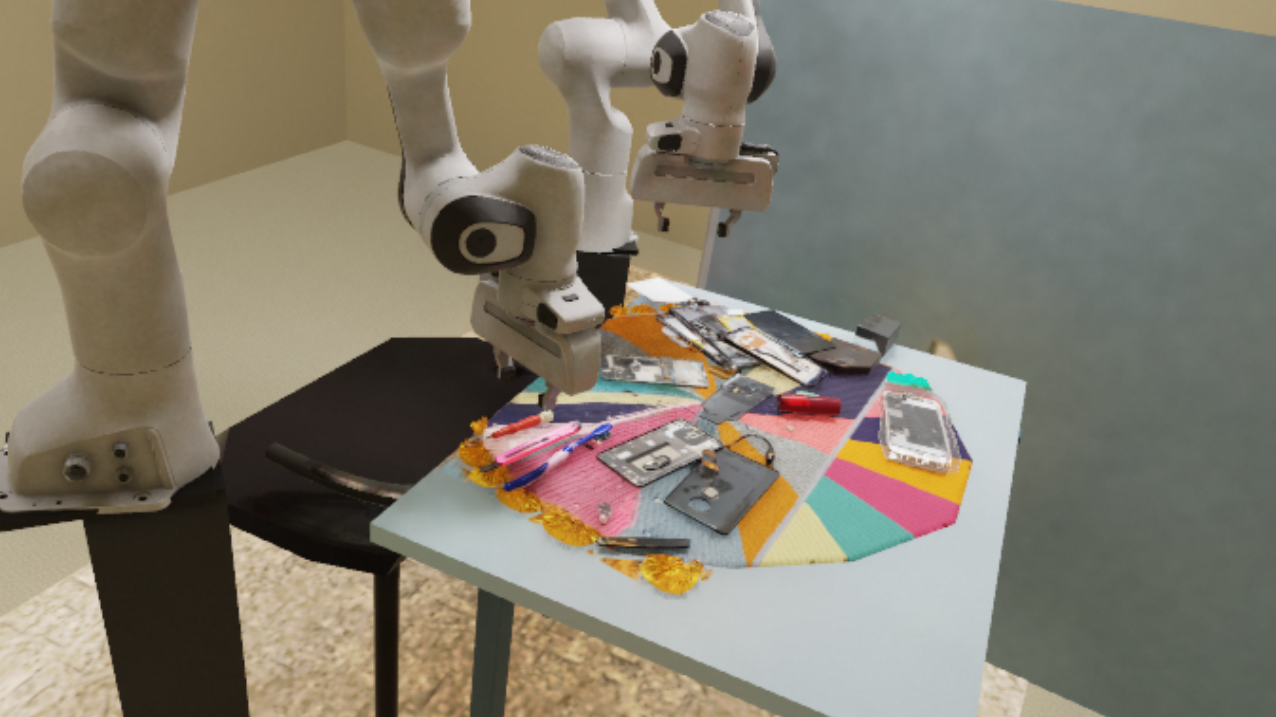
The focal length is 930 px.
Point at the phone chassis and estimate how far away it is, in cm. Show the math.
Pixel: (802, 368)
Endpoints: (732, 331), (820, 381)
Apparent size = sqrt((820 - 732)^2 + (381 - 331)^2) = 101 px
Physical size: about 15.9 cm
Distance = focal length * physical size / apparent size = 930 * 15.9 / 101 = 146.4 cm
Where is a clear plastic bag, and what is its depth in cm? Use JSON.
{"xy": [933, 448], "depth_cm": 120.7}
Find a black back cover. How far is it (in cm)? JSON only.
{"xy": [723, 490], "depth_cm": 110.1}
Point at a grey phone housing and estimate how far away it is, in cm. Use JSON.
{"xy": [643, 450], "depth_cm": 115.3}
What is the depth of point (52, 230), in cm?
76.7
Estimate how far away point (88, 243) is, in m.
0.78
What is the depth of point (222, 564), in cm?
106.0
